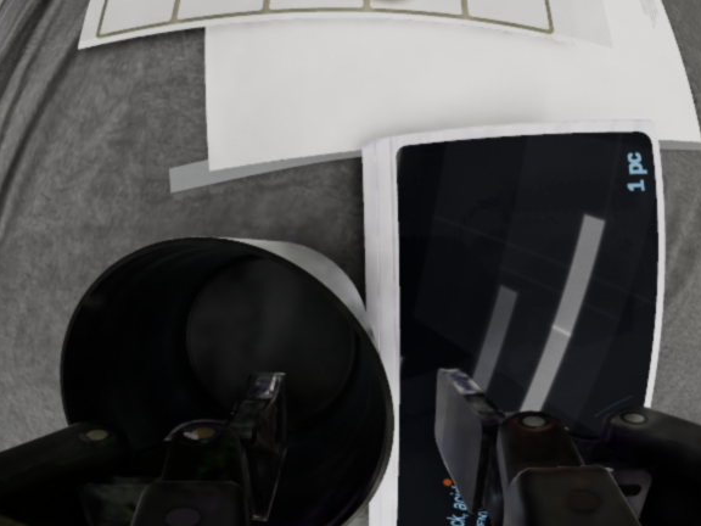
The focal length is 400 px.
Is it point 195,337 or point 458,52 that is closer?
point 195,337

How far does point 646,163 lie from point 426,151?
84 mm

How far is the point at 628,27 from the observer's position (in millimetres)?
173

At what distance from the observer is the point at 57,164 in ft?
0.578

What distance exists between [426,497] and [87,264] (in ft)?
0.671

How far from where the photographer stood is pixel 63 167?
17.4 centimetres

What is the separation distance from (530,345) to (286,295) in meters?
0.093

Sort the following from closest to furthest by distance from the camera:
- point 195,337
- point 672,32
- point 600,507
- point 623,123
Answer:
point 600,507
point 623,123
point 195,337
point 672,32

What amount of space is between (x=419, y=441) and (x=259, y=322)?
0.084 metres

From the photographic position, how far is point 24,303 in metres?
0.180

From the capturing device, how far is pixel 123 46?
17.5 centimetres

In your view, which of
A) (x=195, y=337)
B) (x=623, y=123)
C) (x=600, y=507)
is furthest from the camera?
(x=195, y=337)

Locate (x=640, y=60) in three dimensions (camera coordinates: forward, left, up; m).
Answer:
(0.174, -0.174, 0.121)

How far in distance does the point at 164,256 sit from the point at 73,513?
6.0 cm

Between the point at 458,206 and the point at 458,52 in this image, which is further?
the point at 458,52

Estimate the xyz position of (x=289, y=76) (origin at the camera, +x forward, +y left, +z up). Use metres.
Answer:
(0.174, 0.029, 0.089)

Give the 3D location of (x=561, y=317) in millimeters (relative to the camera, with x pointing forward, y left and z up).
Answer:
(129, -76, -19)

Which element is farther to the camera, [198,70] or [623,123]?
[198,70]

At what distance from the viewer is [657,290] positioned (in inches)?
4.41

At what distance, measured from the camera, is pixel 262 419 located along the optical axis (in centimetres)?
7.4

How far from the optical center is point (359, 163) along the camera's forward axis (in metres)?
0.179

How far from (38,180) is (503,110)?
0.255 metres

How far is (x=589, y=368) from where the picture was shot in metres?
0.125
